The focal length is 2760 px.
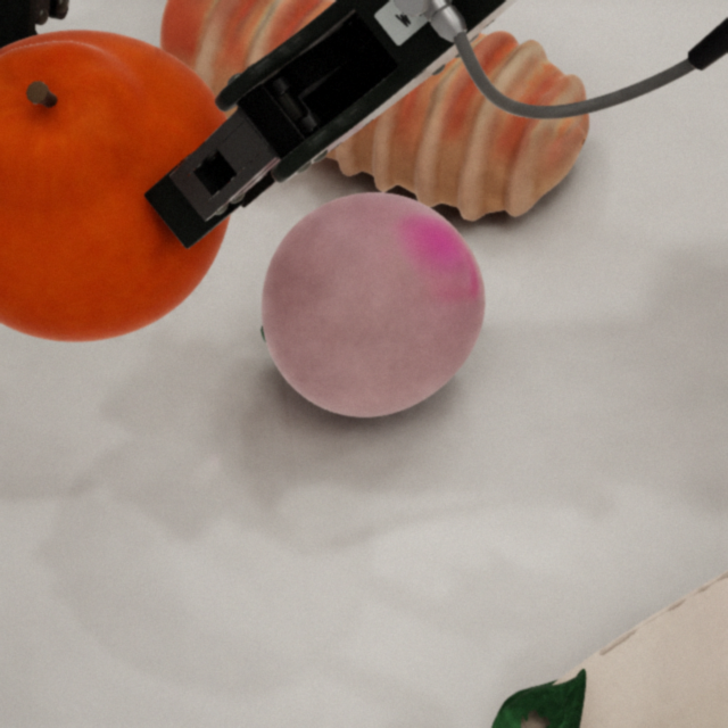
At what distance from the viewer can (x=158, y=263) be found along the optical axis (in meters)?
0.721

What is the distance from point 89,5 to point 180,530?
0.752 feet

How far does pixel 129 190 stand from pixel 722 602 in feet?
0.606

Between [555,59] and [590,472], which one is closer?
[590,472]

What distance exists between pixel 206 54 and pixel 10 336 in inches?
4.34

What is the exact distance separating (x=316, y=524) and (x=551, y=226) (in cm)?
13.9

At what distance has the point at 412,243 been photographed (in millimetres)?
787

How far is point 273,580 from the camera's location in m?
0.784

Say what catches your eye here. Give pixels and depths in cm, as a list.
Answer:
- pink round toy [369, 308]: 78.0 cm

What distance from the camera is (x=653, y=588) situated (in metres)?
0.782

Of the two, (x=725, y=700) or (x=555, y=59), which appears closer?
(x=725, y=700)

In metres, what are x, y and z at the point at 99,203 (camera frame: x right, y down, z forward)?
(-0.068, -0.041, 0.708)

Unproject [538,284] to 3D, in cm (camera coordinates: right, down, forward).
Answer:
(5.4, -2.5, 85.8)

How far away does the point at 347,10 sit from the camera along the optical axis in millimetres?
650

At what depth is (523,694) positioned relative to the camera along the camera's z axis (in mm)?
675

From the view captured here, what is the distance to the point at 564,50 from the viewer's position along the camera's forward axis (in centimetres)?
92.7

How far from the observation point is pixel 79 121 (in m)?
0.701

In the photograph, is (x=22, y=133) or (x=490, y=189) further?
(x=490, y=189)
